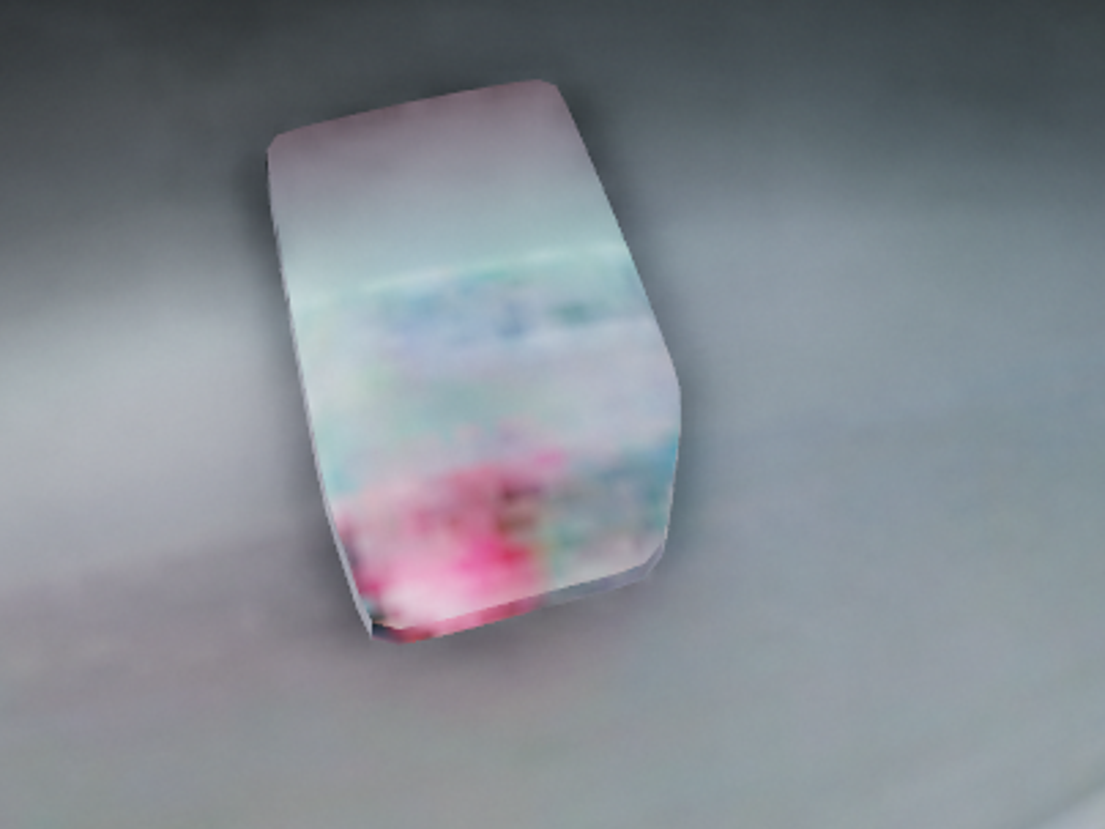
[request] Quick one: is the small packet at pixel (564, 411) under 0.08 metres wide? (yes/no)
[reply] yes
